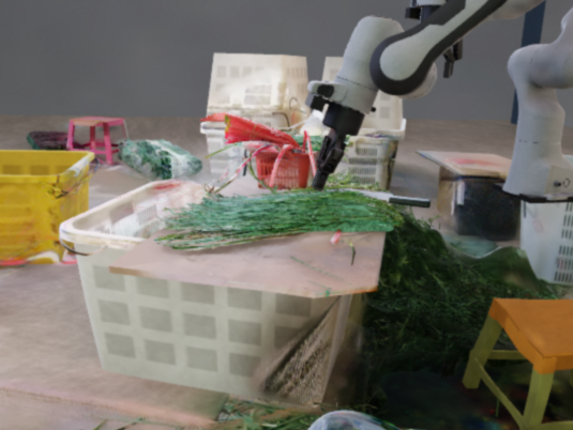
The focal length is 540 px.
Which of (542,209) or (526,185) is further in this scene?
(542,209)

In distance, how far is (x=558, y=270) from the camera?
1.770m

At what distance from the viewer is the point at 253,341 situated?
3.606ft

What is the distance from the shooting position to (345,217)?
3.559ft

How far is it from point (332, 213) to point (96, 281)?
20.09 inches

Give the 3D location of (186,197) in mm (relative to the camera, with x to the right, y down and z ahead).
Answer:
(-272, -49, 1481)

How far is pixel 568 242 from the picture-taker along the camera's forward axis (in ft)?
5.654

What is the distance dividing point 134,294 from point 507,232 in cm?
170.4

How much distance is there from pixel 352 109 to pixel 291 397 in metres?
0.599

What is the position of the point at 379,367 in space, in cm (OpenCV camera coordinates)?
(21.6, 35.4, 126.6)

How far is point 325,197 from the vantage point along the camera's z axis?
111.4 cm

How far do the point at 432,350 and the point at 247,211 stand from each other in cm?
59.5

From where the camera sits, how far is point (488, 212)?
2.262 m

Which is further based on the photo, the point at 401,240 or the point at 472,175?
the point at 472,175

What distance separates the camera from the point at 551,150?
4.566ft

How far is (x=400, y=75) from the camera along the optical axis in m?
0.896

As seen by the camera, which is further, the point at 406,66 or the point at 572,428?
the point at 572,428
